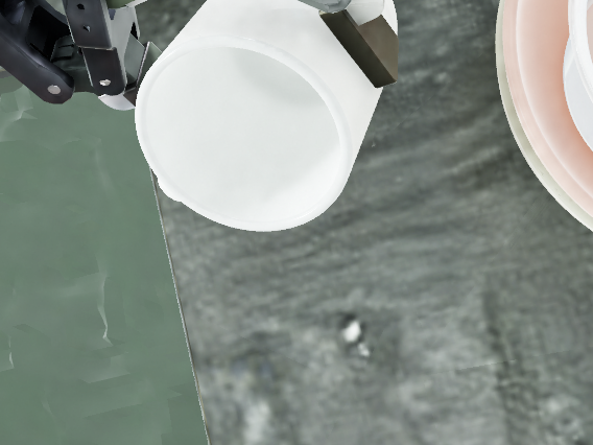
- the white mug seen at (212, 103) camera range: 32 cm.
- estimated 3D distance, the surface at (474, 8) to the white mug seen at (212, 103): 12 cm.
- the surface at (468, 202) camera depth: 37 cm.
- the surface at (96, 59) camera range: 28 cm.
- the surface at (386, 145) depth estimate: 37 cm.
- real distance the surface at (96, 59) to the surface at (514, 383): 20 cm.
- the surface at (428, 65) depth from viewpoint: 37 cm.
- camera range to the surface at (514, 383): 36 cm.
